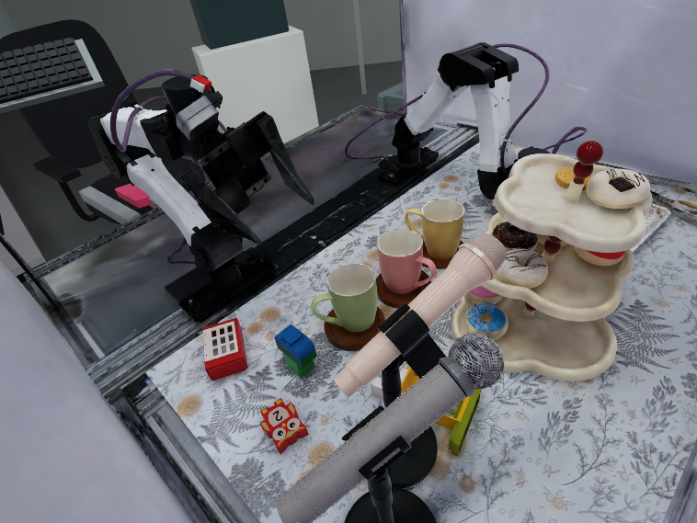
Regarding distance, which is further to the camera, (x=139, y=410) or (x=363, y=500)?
(x=139, y=410)

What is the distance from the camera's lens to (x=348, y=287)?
2.527 ft

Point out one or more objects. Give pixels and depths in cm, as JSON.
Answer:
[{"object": "silver microphone", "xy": [467, 364], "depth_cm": 35.9}, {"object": "pink microphone", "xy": [479, 261], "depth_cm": 45.4}, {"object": "pink cup", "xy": [394, 272], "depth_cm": 76.6}, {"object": "black microphone stand", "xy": [374, 503], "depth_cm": 42.6}, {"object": "red owl toy", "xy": [276, 419], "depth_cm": 63.4}]

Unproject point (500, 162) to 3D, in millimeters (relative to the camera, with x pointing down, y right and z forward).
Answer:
(-202, 310, 870)

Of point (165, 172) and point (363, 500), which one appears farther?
point (165, 172)

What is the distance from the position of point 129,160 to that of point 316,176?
543 mm

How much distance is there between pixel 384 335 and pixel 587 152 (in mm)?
338

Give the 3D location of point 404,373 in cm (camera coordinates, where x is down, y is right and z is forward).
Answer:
(17.1, 8.5, 65.2)

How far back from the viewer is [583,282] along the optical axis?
620mm

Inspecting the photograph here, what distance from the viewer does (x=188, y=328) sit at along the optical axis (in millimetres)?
833

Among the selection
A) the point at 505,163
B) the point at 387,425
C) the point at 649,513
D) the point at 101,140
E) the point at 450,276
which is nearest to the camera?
the point at 387,425

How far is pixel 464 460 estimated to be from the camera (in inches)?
22.66

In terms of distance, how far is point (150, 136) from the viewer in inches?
25.13

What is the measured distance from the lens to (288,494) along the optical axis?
14.27 inches

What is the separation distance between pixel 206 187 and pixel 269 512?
42.1 centimetres

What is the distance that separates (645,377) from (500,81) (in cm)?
56.6

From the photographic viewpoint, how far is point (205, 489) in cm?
60.2

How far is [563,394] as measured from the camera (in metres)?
0.630
